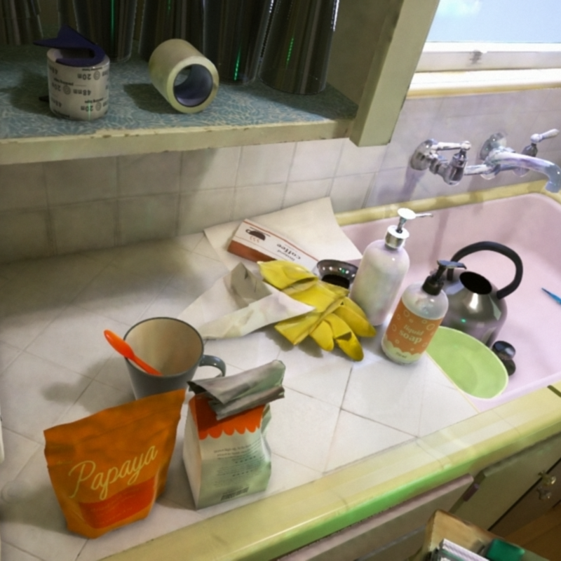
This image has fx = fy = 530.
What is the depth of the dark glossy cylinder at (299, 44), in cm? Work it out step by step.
Real size ≈ 7.5 cm
Endpoints: (267, 39), (330, 49)
Apparent size = √((330 - 267)² + (49 - 39)²) = 64 px
Depth = focal length · real size / apparent size = 530 · 7.5 / 64 = 62.1 cm
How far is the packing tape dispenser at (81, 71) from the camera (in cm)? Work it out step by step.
Real size ≈ 5.4 cm
Endpoints: (47, 75), (109, 68)
Apparent size = √((109 - 47)² + (75 - 68)²) = 62 px
Depth = focal length · real size / apparent size = 530 · 5.4 / 62 = 46.2 cm
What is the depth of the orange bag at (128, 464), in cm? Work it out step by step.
Real size ≈ 12.3 cm
Endpoints: (54, 489), (173, 449)
Apparent size = √((173 - 54)² + (489 - 449)²) = 126 px
Depth = focal length · real size / apparent size = 530 · 12.3 / 126 = 51.7 cm
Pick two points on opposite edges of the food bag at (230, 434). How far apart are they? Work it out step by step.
Real size ≈ 9.5 cm
Endpoints: (184, 432), (266, 436)
Apparent size = √((266 - 184)² + (436 - 432)²) = 82 px
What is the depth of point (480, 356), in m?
1.043
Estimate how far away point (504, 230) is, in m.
1.407
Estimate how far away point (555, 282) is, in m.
1.370
